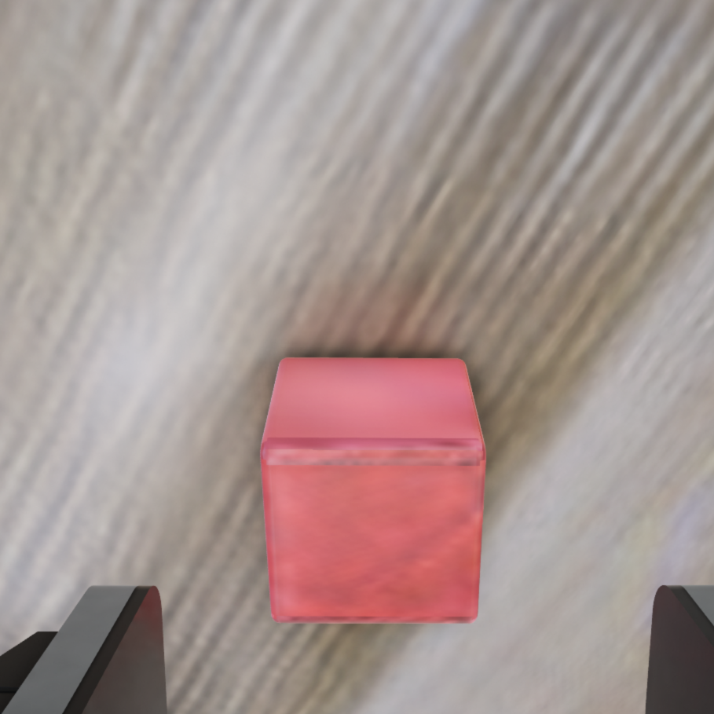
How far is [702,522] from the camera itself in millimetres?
154

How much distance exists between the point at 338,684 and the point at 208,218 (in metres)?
0.092

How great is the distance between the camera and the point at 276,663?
16.7 cm

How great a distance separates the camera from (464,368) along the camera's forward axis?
13.6cm

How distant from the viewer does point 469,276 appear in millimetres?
136

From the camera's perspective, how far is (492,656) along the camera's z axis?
0.546 ft

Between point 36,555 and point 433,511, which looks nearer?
point 433,511

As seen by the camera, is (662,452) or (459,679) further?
(459,679)

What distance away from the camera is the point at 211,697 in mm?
171

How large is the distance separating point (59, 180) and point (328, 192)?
0.039 metres

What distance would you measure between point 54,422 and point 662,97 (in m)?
0.106

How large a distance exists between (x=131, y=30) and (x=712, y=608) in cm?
10.2

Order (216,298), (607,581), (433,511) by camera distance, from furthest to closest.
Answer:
(607,581)
(216,298)
(433,511)

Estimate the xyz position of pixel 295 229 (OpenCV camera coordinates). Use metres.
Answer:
(-0.009, -0.019, 0.133)

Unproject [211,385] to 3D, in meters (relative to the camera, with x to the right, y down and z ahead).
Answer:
(-0.023, 0.005, 0.144)

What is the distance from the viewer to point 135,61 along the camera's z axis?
124 millimetres

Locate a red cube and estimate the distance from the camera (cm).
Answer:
(356, 481), 11.5 cm

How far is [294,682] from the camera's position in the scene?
0.555 feet
